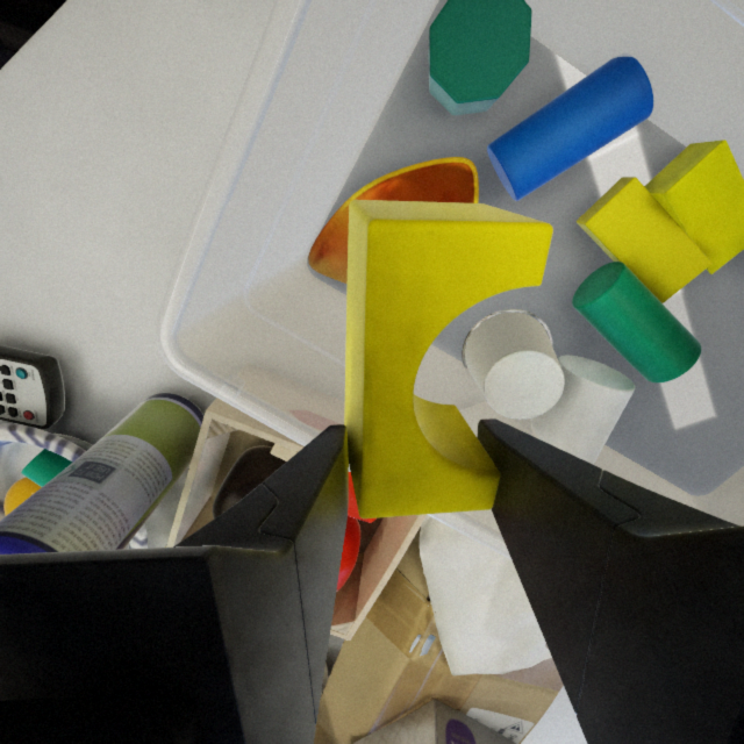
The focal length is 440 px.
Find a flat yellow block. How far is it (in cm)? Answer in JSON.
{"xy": [663, 263], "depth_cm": 21.6}
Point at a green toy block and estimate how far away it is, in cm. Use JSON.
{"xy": [459, 76], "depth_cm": 17.4}
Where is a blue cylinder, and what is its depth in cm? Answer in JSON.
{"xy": [610, 95], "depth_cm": 18.0}
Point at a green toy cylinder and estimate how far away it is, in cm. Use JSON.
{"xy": [622, 295], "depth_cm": 20.9}
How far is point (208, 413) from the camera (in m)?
0.227
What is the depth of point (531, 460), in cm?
8.0
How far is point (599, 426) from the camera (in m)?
0.229
